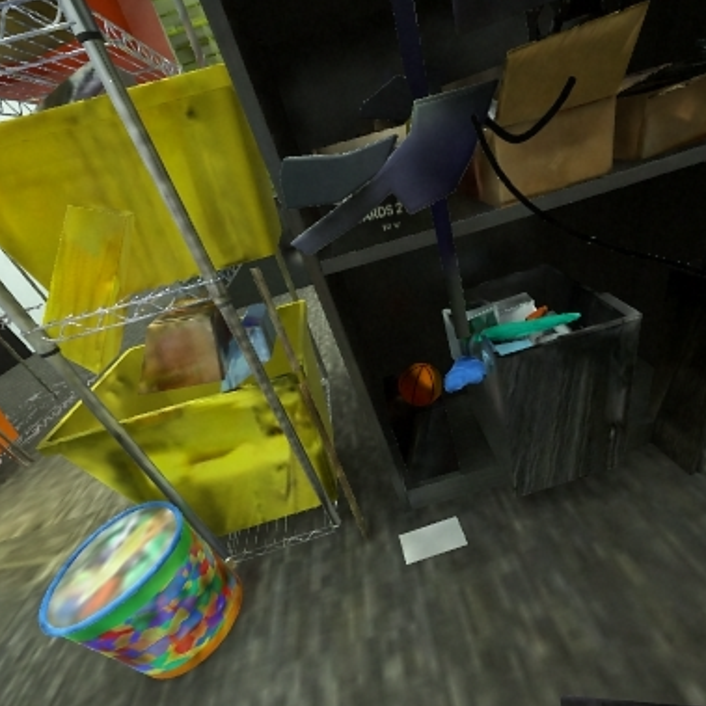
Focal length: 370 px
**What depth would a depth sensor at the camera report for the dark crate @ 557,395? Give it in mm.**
Roughly 715 mm from the viewpoint.

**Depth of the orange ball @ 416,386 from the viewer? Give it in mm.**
It's roughly 857 mm from the lens.

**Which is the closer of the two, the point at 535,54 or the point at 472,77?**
The nearer one is the point at 535,54.

